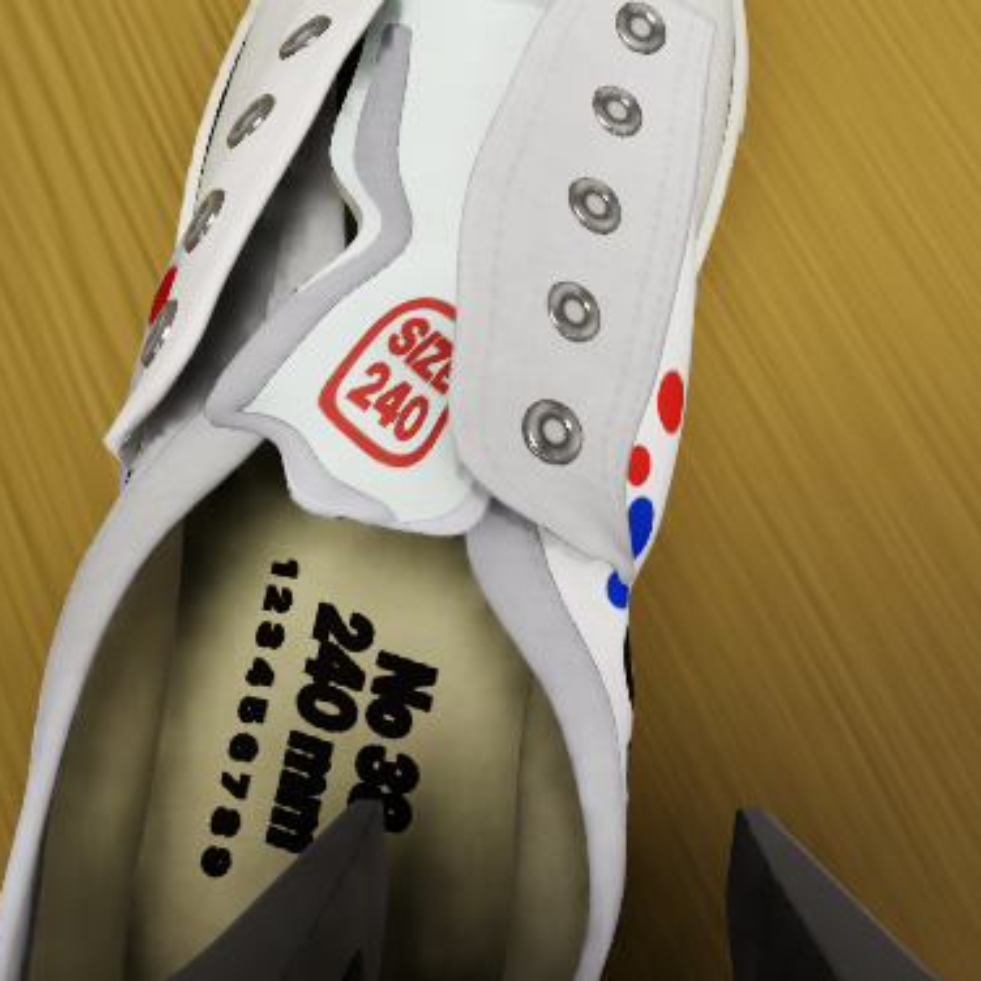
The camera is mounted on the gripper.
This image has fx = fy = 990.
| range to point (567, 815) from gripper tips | 26 mm. |
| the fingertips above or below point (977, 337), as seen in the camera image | Below. |
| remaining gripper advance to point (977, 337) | 93 mm. |
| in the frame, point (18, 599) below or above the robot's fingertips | Above. |
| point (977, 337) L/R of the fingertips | Right. |
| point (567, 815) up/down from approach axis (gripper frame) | Down by 15 mm. |
